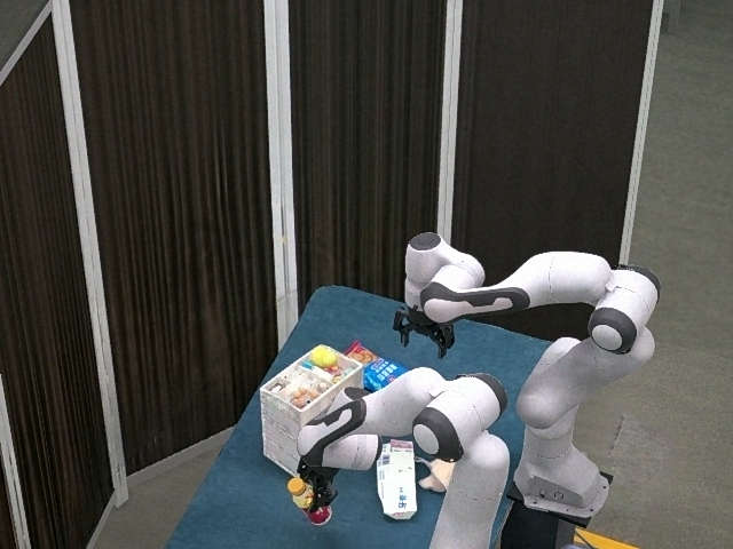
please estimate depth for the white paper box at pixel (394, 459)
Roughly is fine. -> Roughly 4.5 metres from the viewpoint.
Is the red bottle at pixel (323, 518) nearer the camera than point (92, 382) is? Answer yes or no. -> yes
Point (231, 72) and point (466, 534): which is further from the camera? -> Point (231, 72), it's more distant.
